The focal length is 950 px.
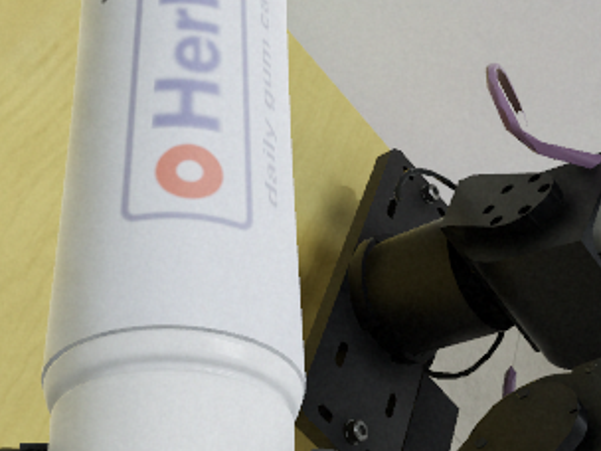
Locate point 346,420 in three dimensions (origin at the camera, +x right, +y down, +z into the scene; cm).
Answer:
(2.1, 9.2, 45.9)

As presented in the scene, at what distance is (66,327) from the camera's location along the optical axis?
9.4 centimetres

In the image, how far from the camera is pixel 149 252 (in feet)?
0.310

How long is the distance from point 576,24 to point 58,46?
12.21 inches

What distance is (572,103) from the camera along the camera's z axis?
63.1cm

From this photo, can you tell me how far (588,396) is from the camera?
1.026ft

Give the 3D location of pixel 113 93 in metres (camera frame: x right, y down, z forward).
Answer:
(-0.022, -0.015, 0.109)

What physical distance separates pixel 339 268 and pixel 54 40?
0.188 metres

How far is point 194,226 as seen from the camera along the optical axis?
0.097 meters

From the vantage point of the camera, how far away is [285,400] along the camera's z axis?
9.7cm

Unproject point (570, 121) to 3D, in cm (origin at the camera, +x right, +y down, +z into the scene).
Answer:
(17.2, -6.7, 64.4)

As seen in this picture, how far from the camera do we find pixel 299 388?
9.9 cm

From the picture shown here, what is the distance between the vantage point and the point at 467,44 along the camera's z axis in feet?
2.033

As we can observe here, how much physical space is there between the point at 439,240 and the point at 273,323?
1.245ft

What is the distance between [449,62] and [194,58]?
53.9cm

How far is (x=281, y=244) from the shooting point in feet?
0.341
